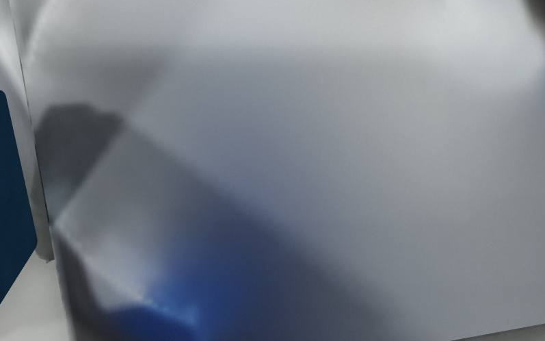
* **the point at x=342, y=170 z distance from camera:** 0.084 meters
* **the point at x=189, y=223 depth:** 0.087 meters
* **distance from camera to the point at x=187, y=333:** 0.086 meters
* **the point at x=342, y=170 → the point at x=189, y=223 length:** 0.021 meters
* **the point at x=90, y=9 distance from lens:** 0.090 meters
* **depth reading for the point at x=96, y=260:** 0.088 meters
